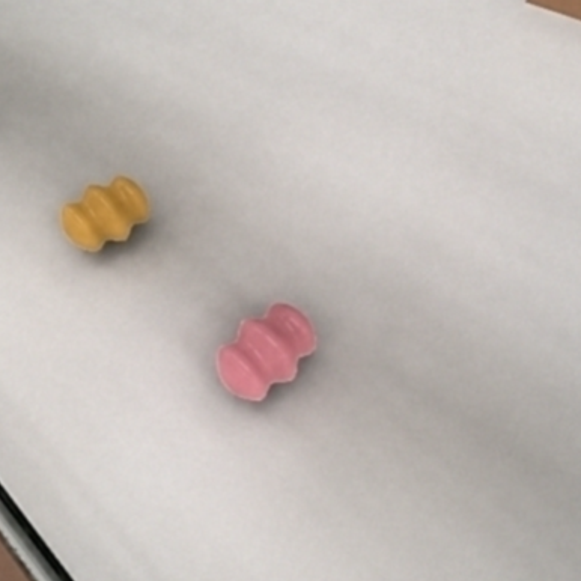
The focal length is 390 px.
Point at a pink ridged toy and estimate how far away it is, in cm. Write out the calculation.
Location: (273, 337)
Endpoints: (228, 388), (303, 313)
Apparent size = √((303 − 228)² + (388 − 313)²) = 106 px
True size ≈ 3.6 cm
Depth = focal length × true size ÷ apparent size = 390 × 3.6 ÷ 106 = 13.2 cm
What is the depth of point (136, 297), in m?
0.164
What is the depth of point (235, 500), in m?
0.126
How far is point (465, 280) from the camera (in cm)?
17.5
